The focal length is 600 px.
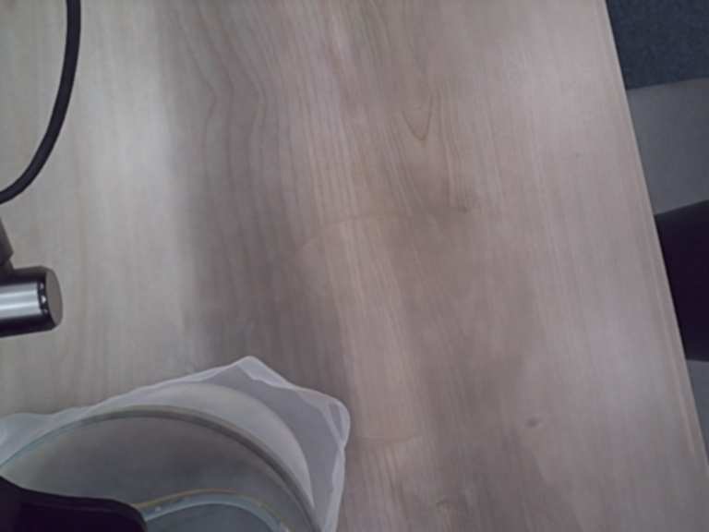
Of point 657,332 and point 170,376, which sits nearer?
point 170,376

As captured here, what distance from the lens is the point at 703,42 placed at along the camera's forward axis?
1.04 m

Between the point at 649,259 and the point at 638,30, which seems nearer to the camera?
the point at 649,259

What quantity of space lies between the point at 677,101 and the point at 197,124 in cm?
64.9

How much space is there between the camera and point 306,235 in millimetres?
354

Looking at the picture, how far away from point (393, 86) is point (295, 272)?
0.423ft

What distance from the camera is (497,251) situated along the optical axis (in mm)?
364

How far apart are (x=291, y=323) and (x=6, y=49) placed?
0.23m

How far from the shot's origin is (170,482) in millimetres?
177

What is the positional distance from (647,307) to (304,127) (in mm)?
238

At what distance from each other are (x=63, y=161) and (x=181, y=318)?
4.45 inches

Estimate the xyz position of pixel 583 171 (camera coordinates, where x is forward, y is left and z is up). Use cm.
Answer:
(37.3, -14.3, 5.9)

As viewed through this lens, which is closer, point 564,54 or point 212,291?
point 212,291

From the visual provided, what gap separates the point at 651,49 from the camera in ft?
3.37

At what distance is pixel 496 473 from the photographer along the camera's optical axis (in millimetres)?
353

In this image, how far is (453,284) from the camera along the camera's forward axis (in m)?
0.36

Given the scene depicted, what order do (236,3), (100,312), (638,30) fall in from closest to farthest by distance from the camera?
(100,312) < (236,3) < (638,30)

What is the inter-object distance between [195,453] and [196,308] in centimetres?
16.5

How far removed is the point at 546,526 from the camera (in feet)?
1.16

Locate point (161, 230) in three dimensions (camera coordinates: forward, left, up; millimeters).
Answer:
(346, 112, 21)

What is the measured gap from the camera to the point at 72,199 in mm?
343

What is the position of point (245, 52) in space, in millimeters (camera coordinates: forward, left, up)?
(359, 66, 128)

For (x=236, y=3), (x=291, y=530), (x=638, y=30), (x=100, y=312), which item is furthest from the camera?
(x=638, y=30)
